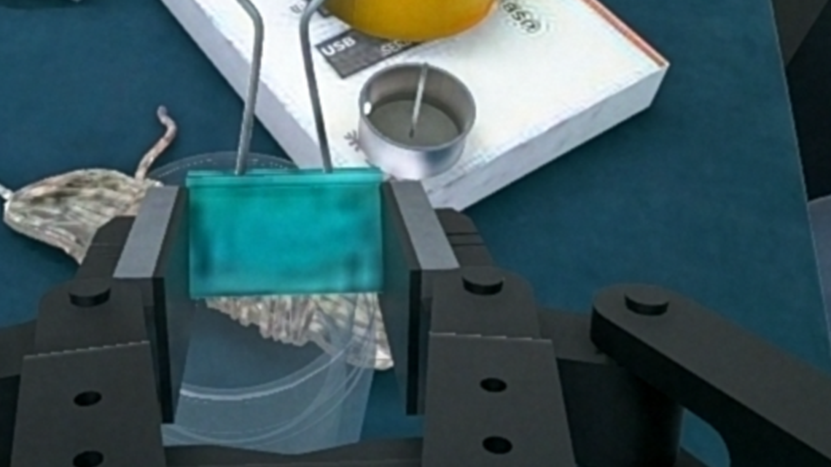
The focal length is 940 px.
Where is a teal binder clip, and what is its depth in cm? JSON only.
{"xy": [301, 249], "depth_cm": 15.2}
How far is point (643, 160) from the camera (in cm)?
46.0
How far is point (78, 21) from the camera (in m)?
0.498
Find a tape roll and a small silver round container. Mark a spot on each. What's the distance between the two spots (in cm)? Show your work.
Tape roll: pixel (440, 3), depth ≈ 44.0 cm
Small silver round container: pixel (430, 128), depth ≈ 41.6 cm
Gap across the image ≈ 5.9 cm
Depth gap = 44.0 - 41.6 = 2.4 cm
Distance = √(gap across the image² + depth gap²) = √(5.9² + 2.4²) = 6.4 cm
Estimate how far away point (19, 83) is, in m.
0.469
